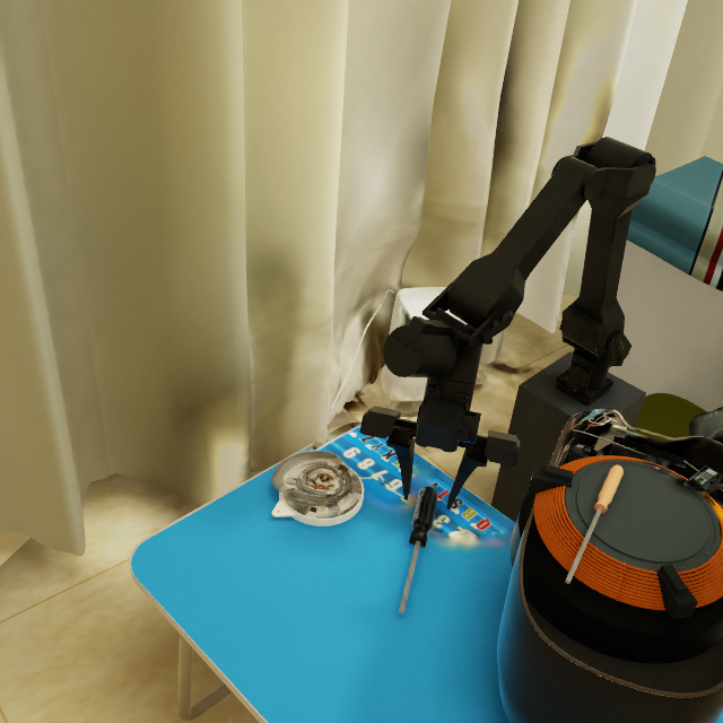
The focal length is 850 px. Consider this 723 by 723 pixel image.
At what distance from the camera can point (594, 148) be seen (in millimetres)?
1034

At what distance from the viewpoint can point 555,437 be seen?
1.285 m

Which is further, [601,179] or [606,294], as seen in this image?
[606,294]

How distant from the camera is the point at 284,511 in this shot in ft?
3.403

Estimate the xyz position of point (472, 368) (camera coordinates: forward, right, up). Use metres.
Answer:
(0.987, 0.129, -0.009)

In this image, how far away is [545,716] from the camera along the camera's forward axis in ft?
2.508

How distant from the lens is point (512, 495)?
140.3 cm

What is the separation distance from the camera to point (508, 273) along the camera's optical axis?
3.142 ft

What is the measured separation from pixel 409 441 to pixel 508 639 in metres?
0.293

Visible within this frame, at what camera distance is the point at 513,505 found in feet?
4.627

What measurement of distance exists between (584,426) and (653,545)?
0.189 m

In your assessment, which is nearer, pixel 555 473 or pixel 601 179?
pixel 555 473

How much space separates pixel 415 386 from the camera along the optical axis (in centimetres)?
161.6

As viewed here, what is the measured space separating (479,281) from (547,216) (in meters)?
0.108

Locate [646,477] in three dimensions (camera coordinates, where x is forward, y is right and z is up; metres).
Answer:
(0.863, 0.290, -0.118)

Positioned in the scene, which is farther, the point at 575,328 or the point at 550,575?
the point at 575,328

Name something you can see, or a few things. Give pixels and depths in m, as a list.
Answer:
- round mechanical component (313, 477): 1.069 m
- black handled screwdriver (427, 514): 1.039 m

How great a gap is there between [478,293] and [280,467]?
1.104 feet
